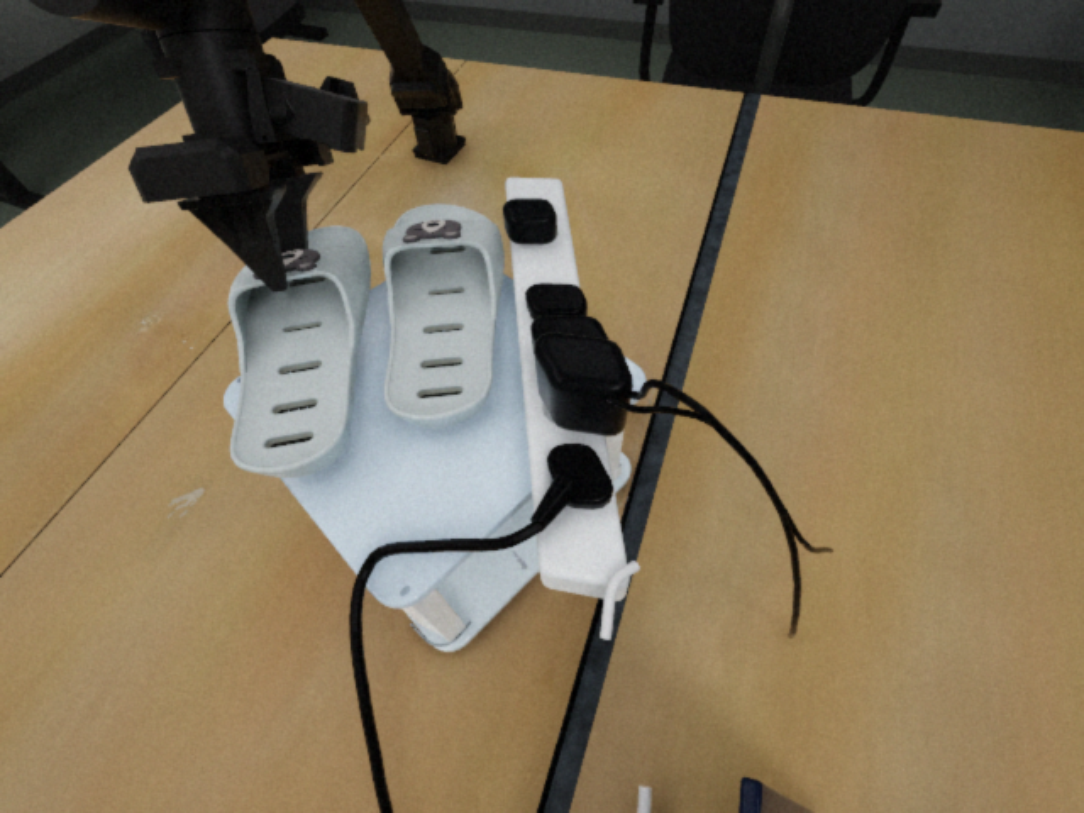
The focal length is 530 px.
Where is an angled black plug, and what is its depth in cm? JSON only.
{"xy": [586, 486], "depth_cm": 30.5}
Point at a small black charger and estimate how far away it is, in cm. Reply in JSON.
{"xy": [537, 214], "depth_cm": 42.4}
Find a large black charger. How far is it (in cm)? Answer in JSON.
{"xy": [576, 397], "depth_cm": 30.3}
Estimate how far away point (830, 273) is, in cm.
66.4
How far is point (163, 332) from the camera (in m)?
0.671
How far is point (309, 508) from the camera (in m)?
0.357
